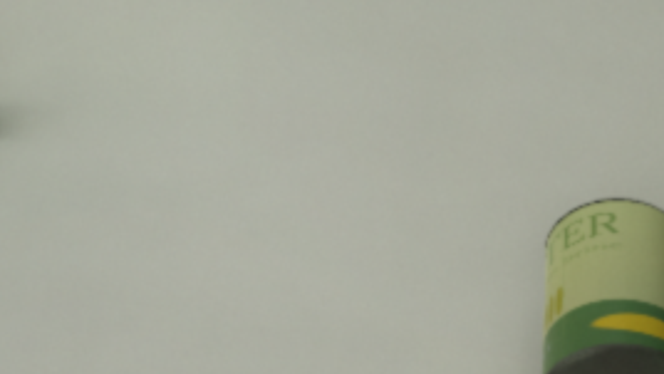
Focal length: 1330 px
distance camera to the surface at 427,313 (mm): 432
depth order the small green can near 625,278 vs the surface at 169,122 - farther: surface at 169,122
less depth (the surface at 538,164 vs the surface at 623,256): surface at 623,256
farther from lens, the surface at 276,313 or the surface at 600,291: surface at 276,313
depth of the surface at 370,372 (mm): 416
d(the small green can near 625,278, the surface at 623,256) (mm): 9
